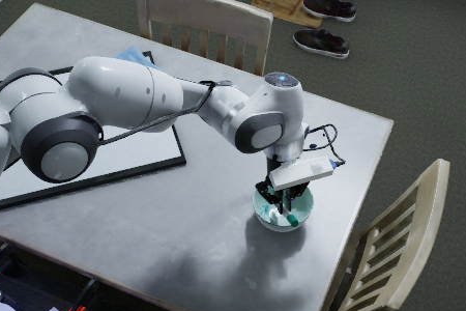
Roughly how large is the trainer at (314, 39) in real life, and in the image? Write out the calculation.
True span: about 28.4 cm
Edges: (294, 35), (348, 47)
Apparent span = sqrt((348 - 294)^2 + (47 - 35)^2) = 55 px
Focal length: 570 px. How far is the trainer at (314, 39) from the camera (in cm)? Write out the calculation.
Distance from the camera = focal length * true span / apparent span = 570 * 28.4 / 55 = 294.3 cm
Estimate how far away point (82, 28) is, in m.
1.776
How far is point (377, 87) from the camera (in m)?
2.735
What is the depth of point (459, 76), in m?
2.800
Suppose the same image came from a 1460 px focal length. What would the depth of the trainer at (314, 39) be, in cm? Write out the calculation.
Distance from the camera = focal length * true span / apparent span = 1460 * 28.4 / 55 = 753.9 cm
